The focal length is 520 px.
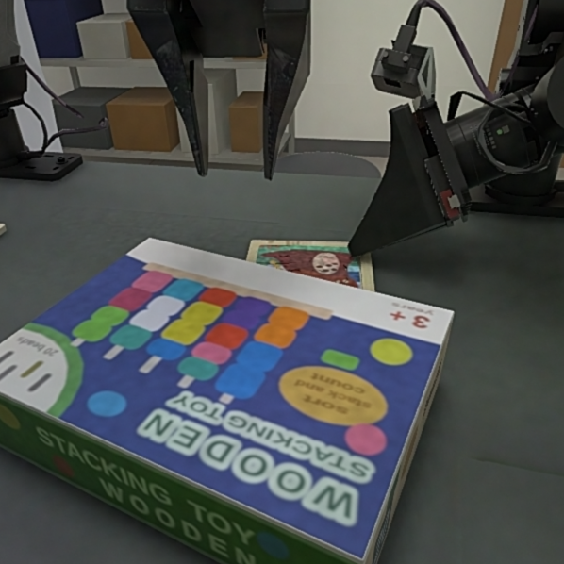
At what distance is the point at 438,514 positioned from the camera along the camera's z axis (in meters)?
0.26

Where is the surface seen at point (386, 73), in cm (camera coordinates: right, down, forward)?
(8.5, -17.2, 44.0)

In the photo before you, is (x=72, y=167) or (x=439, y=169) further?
(x=72, y=167)

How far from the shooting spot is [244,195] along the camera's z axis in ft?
1.92

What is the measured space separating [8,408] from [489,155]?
34.4 cm

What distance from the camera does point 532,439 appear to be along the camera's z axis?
303 millimetres

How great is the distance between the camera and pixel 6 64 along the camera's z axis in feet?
1.89

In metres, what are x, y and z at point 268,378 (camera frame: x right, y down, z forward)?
(-0.007, 0.049, 0.263)

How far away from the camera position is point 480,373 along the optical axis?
34.7 cm

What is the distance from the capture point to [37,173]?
62.5 cm

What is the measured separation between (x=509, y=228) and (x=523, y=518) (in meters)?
0.31

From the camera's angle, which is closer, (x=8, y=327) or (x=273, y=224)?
(x=8, y=327)

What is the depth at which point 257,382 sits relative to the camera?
260mm

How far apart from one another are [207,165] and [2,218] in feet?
1.05

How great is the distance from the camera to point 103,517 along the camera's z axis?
0.856ft

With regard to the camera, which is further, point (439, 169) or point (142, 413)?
point (439, 169)

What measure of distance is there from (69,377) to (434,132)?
30.9cm
